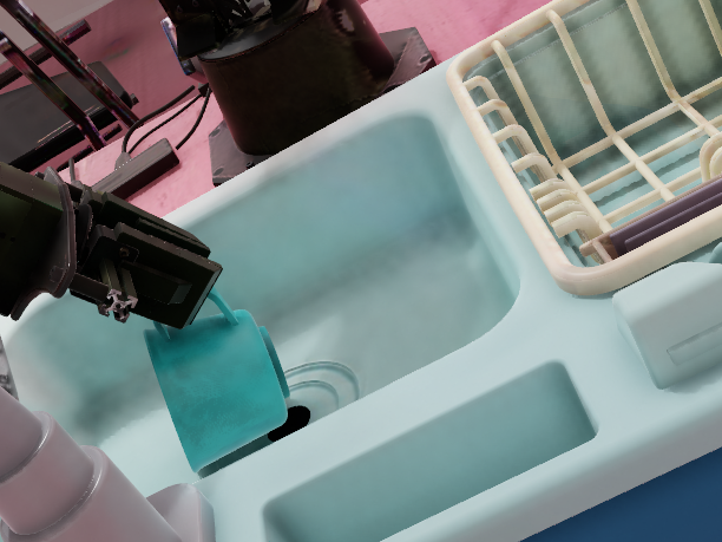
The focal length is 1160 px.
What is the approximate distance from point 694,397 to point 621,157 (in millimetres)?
227

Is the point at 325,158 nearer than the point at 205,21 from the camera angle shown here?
Yes

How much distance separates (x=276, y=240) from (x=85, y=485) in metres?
0.241

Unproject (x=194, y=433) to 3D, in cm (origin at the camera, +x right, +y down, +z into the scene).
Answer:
(-6.4, 6.3, 44.3)

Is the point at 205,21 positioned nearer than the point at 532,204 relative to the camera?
No

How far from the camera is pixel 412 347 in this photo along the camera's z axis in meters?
0.480

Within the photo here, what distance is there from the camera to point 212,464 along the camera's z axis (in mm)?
481

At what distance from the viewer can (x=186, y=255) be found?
0.428m

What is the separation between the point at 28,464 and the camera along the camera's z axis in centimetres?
29.4

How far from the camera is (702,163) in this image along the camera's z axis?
1.319 feet

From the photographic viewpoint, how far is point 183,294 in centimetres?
42.8

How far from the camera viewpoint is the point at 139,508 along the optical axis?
31.9 centimetres

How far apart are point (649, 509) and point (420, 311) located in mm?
194

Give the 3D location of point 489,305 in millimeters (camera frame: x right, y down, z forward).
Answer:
(52, 14, 478)

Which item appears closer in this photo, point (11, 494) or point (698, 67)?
point (11, 494)

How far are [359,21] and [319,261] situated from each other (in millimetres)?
210

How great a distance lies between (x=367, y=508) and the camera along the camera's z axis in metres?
0.352
